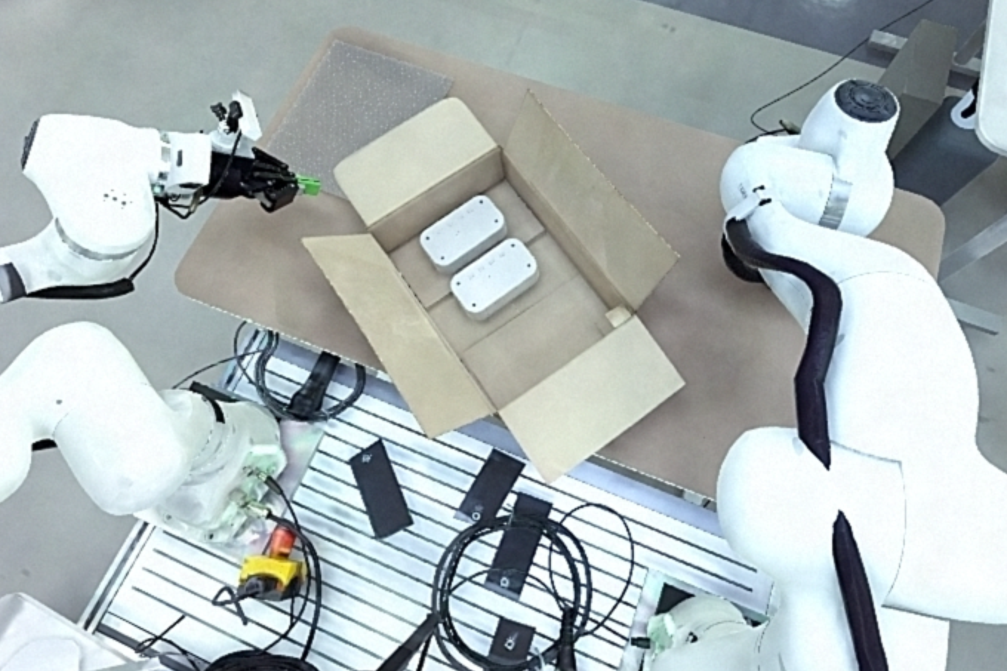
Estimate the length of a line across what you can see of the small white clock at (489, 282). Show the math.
Real size ≈ 13.7 cm
Endpoints: (460, 303), (531, 253)
Size in the image = sqrt((531 - 460)^2 + (303 - 253)^2) = 87 px
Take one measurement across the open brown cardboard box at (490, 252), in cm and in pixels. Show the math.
Real size ≈ 58.6 cm
Endpoints: (404, 123), (614, 438)
Size in the image = sqrt((614 - 404)^2 + (438 - 123)^2) = 379 px
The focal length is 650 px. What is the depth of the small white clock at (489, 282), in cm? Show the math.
Distance from the camera = focal length * real size / size in the image = 650 * 13.7 / 87 = 102.4 cm
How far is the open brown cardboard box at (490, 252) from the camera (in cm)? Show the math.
Distance from the camera = focal length * real size / size in the image = 650 * 58.6 / 379 = 100.5 cm
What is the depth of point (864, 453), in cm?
45.2
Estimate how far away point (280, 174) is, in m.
0.967
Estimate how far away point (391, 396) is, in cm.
115.1
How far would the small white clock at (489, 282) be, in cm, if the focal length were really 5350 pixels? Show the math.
Distance from the camera = focal length * real size / size in the image = 5350 * 13.7 / 87 = 842.5 cm
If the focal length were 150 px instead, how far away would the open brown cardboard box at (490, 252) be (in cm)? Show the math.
Distance from the camera = focal length * real size / size in the image = 150 * 58.6 / 379 = 23.2 cm
